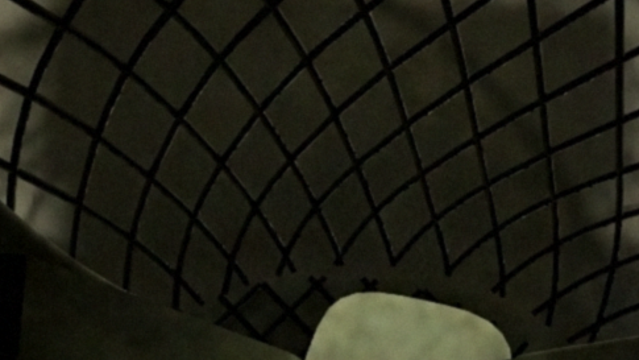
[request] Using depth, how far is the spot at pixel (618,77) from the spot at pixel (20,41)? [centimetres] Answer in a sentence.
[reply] The real-world distance between the spot at pixel (618,77) and the spot at pixel (20,41) is approximately 9.0 cm.
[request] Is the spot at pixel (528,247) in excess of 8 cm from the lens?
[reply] Yep
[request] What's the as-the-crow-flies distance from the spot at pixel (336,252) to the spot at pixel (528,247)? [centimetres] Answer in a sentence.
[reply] The estimated distance from the spot at pixel (528,247) to the spot at pixel (336,252) is 3.5 cm.
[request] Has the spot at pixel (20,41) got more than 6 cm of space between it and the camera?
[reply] Yep
